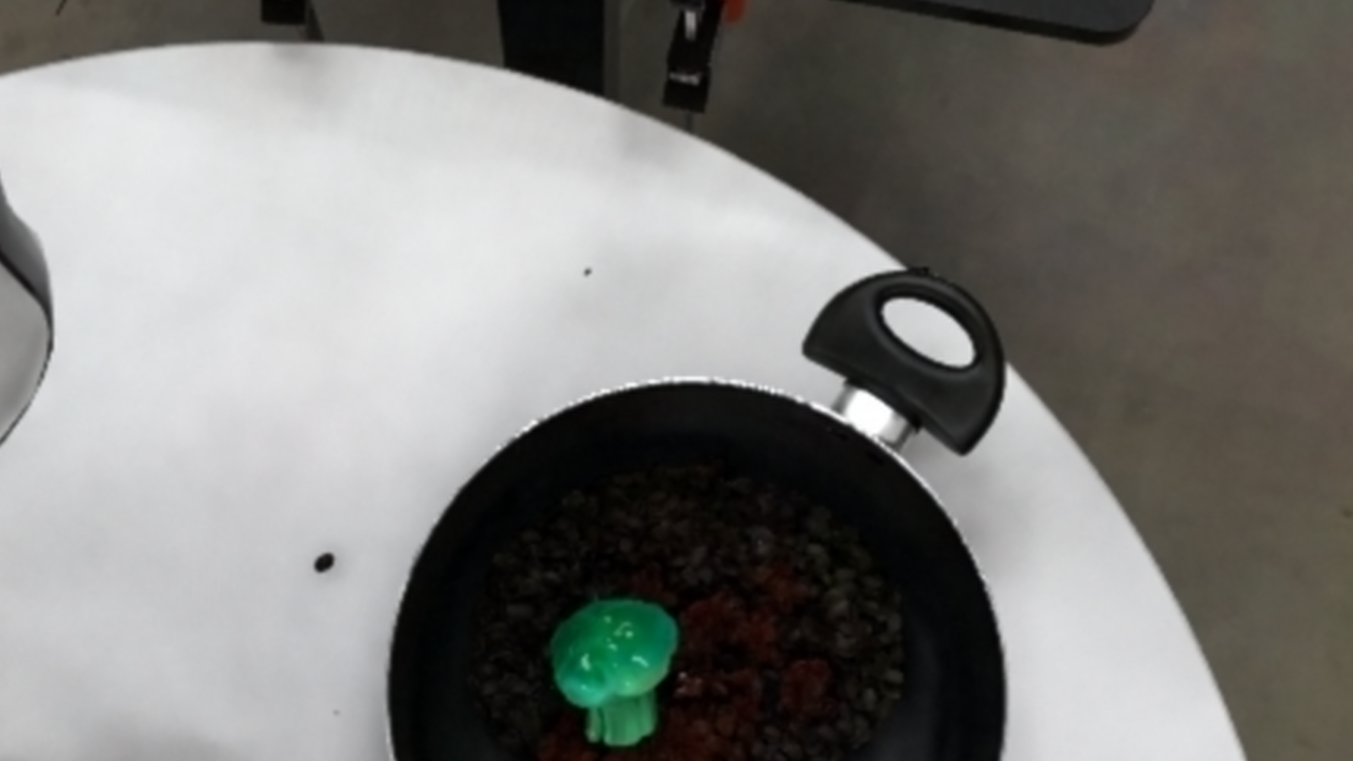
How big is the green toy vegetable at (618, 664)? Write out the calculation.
True size ≈ 5.3 cm
Edge pixels: (604, 722), (634, 604)
Size in the image = √((634 − 604)² + (722 − 604)²) = 122 px
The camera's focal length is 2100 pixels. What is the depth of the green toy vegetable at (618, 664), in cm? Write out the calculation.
Depth = focal length × true size ÷ size in the image = 2100 × 5.3 ÷ 122 = 91.2 cm
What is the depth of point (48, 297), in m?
0.628
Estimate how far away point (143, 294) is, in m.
0.971
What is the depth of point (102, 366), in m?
0.960
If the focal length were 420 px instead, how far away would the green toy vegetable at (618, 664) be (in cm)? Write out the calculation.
Depth = focal length × true size ÷ size in the image = 420 × 5.3 ÷ 122 = 18.2 cm
